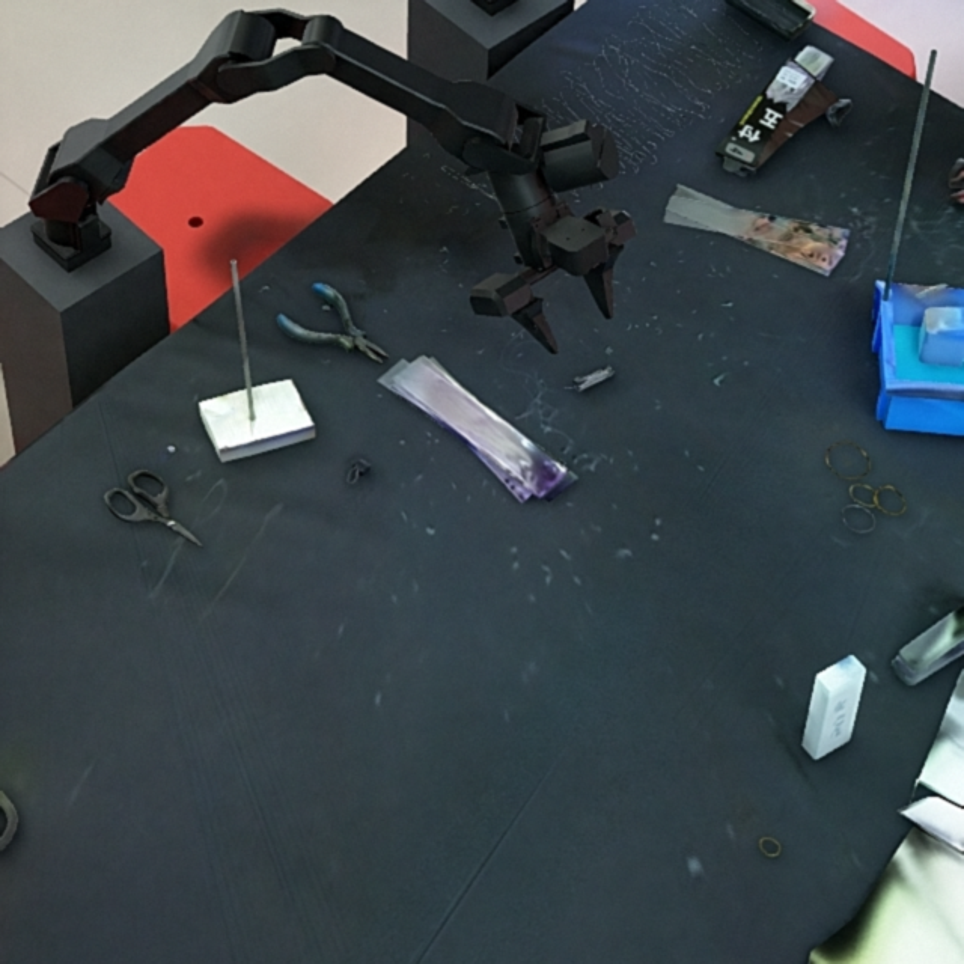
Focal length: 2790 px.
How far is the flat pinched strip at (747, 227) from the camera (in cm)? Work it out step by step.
Physical size ≈ 19.8 cm
Opposite edges: (671, 197), (835, 263)
Apparent size = √((835 − 671)² + (263 − 197)²) = 177 px
Depth = focal length × physical size ÷ apparent size = 2790 × 19.8 ÷ 177 = 312.1 cm
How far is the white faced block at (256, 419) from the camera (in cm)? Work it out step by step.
Physical size ≈ 10.3 cm
Opposite edges: (208, 433), (304, 406)
Apparent size = √((304 − 208)² + (433 − 406)²) = 100 px
Depth = focal length × physical size ÷ apparent size = 2790 × 10.3 ÷ 100 = 287.4 cm
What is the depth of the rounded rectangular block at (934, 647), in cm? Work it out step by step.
Physical size ≈ 3.9 cm
Opposite edges: (924, 632), (947, 664)
Apparent size = √((947 − 924)² + (664 − 632)²) = 39 px
Depth = focal length × physical size ÷ apparent size = 2790 × 3.9 ÷ 39 = 279.0 cm
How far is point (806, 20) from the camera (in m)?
3.241
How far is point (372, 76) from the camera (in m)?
2.731
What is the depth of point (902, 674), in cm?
269.1
